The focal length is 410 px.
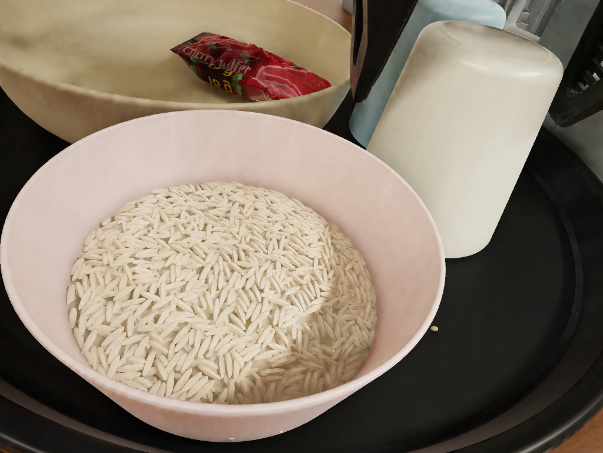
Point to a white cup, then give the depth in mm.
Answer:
(457,125), 156 mm

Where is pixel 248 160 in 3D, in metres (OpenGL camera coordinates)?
(-0.022, 0.027, -0.172)

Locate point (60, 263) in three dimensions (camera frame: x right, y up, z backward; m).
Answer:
(-0.071, -0.011, -0.121)

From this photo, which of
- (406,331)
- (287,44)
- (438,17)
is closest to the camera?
(406,331)

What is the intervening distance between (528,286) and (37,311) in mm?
187

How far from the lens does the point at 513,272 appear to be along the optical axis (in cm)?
19.2

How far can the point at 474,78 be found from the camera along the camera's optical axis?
14.7 cm

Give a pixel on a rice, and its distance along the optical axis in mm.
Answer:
(263, 299), 131 mm

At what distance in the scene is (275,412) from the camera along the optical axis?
3.07 inches

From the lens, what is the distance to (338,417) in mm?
128

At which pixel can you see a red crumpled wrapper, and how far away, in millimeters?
(226,62), 266 millimeters

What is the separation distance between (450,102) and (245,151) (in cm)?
8.2

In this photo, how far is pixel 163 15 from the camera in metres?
0.305

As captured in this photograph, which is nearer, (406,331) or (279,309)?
(406,331)

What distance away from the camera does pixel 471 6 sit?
204mm

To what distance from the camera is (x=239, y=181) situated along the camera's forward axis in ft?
0.576

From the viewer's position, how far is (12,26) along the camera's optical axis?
0.228 meters

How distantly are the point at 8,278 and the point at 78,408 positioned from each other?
1.95 inches

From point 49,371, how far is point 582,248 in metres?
0.238
